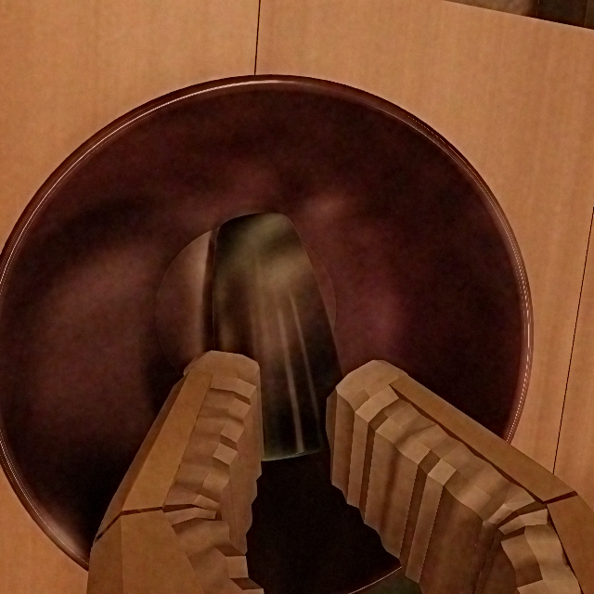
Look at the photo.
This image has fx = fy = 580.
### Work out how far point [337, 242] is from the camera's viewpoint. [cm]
Approximately 20.9 cm.

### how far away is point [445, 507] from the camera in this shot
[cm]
The depth is 9.8 cm.

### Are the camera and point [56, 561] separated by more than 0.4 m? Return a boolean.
False

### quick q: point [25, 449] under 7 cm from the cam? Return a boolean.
False

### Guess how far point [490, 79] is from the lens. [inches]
Its depth is about 8.8 in.

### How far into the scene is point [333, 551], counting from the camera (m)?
It's about 0.173 m away.

